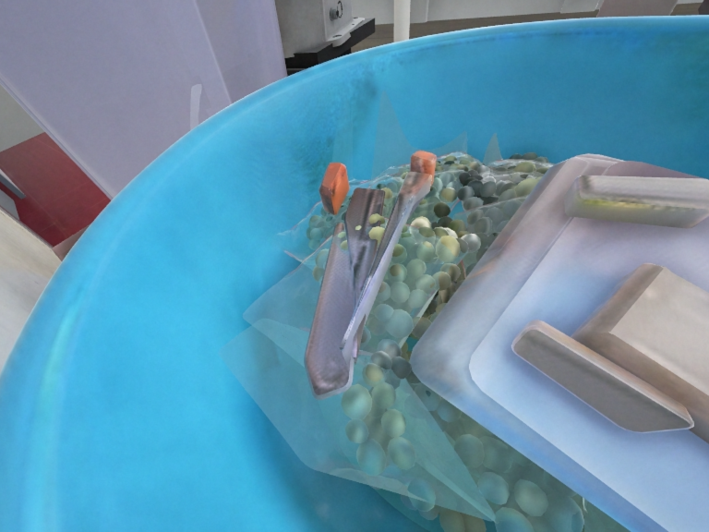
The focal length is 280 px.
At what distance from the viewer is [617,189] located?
0.080 metres

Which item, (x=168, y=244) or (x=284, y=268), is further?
(x=284, y=268)

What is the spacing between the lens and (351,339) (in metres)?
0.071

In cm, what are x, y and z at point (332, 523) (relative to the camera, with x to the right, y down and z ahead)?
(-0.8, 8.2, 8.9)

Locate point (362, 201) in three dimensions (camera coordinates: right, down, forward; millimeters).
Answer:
(1, -26, 114)

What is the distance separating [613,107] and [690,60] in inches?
0.88

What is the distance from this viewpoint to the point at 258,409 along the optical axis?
0.339 feet

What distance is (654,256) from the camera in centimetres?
7.6

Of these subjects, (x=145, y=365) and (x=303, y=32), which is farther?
(x=303, y=32)

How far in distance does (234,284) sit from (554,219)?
0.113 m

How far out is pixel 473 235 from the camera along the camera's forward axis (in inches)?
4.11

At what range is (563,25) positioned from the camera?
139 mm

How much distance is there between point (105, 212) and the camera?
72mm

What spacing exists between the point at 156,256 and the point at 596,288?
0.381ft

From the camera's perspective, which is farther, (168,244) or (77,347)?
(168,244)

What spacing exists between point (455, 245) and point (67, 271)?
10.8cm

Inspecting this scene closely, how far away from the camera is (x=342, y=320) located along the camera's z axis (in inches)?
3.17
